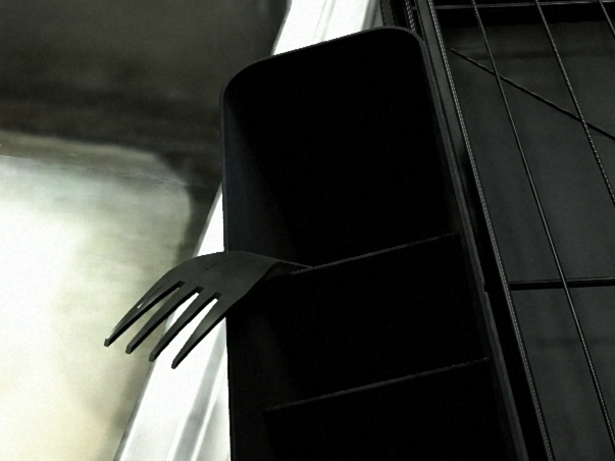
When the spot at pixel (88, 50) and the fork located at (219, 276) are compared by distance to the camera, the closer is the fork located at (219, 276).
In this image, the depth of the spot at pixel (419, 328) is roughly 29 cm.
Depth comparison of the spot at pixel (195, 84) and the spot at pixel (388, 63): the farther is the spot at pixel (195, 84).
